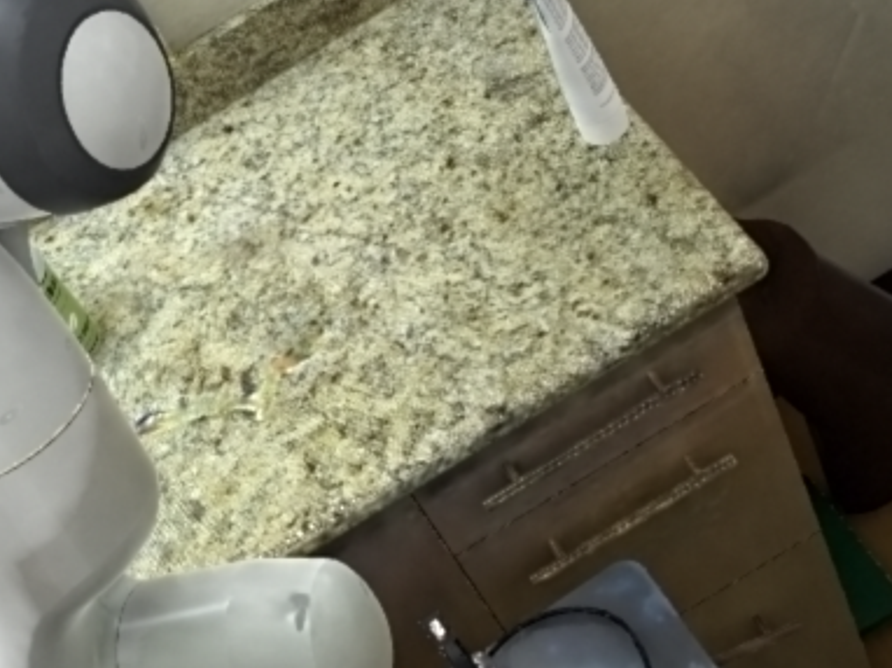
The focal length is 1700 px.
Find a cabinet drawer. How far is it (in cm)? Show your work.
Pixel: (732, 505)
Opposite edges: (502, 624), (791, 449)
Apparent size = √((791 − 502)² + (624 − 449)²) = 338 px
Actual size ≈ 31.0 cm
Depth = focal length × actual size / apparent size = 1700 × 31.0 / 338 = 155.9 cm
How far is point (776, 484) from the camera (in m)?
1.588
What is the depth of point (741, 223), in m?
1.941
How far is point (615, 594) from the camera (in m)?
1.343
